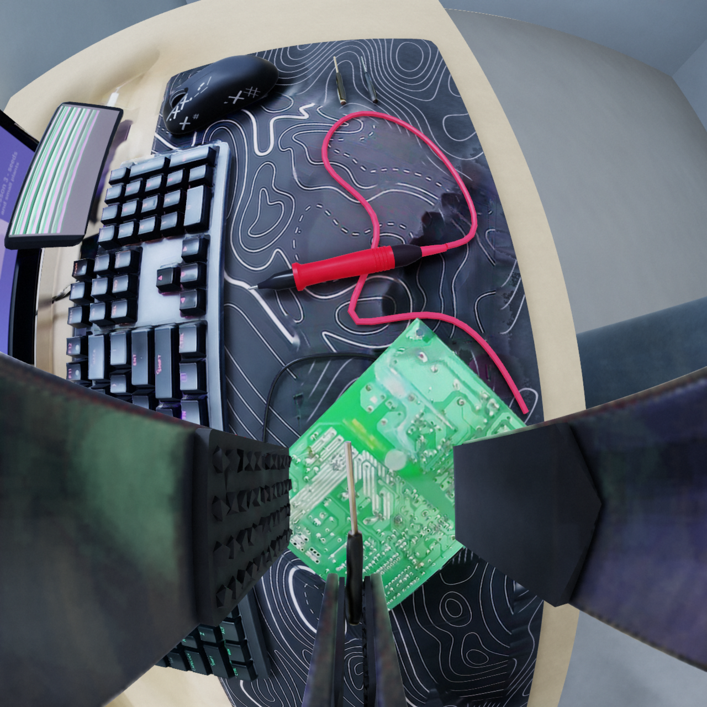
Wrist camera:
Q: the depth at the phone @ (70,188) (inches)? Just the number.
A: 8
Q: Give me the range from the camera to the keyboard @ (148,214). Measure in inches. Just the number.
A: 8
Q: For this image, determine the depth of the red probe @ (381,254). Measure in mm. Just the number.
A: 222
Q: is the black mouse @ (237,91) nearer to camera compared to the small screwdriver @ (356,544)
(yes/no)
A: No
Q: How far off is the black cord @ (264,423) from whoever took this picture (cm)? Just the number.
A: 22
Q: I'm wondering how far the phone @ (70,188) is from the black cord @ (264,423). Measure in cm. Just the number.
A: 25
